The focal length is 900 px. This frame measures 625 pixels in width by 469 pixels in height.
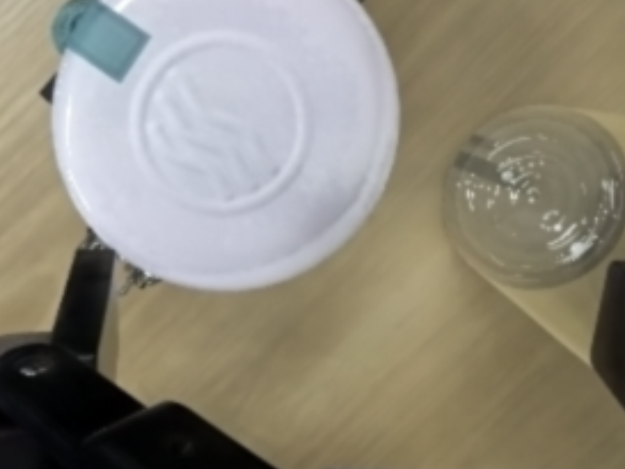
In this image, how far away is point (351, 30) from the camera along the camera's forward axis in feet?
0.780

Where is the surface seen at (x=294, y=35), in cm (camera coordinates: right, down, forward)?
(-0.5, -5.2, 23.6)

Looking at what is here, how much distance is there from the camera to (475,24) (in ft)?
1.360

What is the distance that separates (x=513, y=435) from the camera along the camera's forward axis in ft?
1.488

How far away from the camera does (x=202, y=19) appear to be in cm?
23.2

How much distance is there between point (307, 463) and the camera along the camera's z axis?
44.2cm

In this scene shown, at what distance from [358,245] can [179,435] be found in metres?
0.333

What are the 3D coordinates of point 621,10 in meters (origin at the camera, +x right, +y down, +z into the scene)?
(0.134, -0.100, 0.423)

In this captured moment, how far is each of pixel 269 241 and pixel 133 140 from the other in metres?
0.045

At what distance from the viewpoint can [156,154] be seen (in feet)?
0.772

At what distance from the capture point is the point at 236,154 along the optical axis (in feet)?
0.781

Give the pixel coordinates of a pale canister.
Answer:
[177,145]

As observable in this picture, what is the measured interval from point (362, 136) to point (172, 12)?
5.9 cm

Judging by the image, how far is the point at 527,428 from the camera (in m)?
0.454
